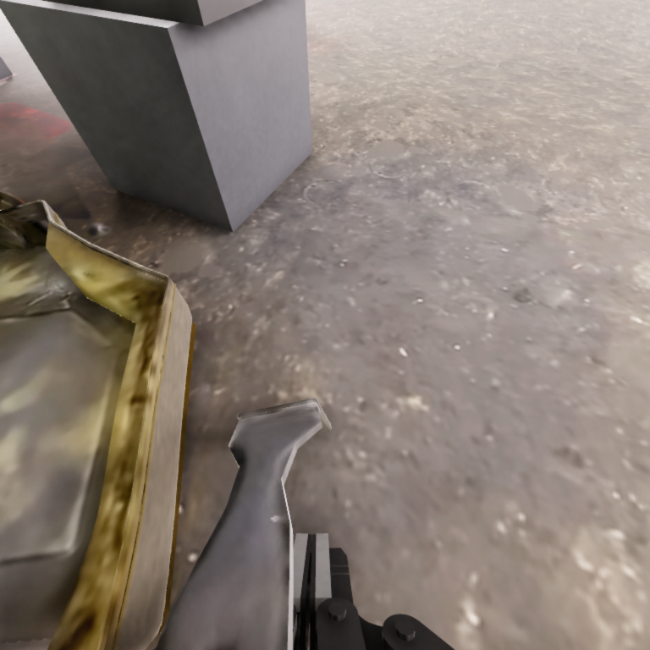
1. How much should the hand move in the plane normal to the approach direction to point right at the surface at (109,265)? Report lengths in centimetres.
12.0 cm to the left, 13.6 cm up
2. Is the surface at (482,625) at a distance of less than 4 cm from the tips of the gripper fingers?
nope
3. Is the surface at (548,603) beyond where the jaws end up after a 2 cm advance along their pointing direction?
nope
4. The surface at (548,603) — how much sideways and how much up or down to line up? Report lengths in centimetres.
9.9 cm to the right, 2.0 cm down
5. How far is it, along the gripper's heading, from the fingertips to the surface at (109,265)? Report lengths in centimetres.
around 4.7 cm
